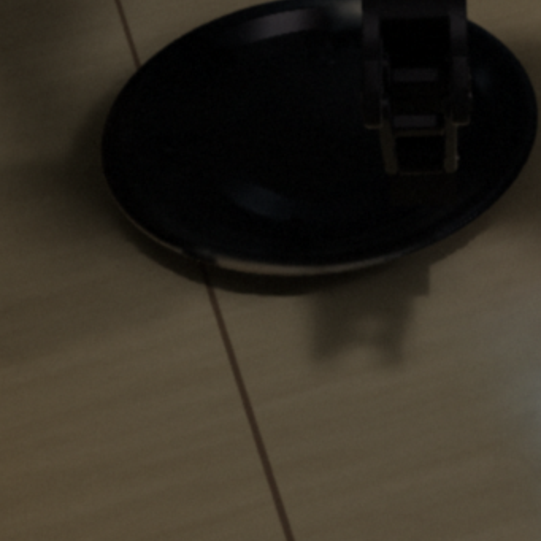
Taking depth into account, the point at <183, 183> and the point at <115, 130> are 3.2 cm apart.
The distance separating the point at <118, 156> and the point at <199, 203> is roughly 3.4 cm.
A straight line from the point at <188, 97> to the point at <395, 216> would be 10.1 cm long.
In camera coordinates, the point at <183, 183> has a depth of 42.7 cm.
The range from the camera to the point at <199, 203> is 41.9 cm.
